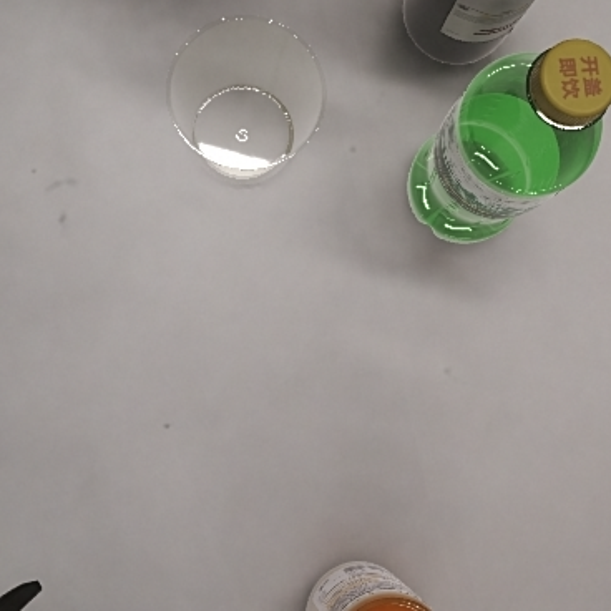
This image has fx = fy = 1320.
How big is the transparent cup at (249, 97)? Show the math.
True span ≈ 7.4 cm
Edges: (200, 28), (292, 157)
Span in the image = √((292 - 200)² + (157 - 28)²) = 158 px
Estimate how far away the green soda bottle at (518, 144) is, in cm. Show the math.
True span ≈ 6.0 cm
Edges: (473, 78), (553, 195)
Span in the image = √((553 - 473)² + (195 - 78)²) = 142 px
Depth = focal length · true span / span in the image = 1320 · 6.0 / 142 = 55.8 cm
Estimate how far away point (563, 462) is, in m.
0.708
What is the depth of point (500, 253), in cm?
72.0
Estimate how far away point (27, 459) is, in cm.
66.4
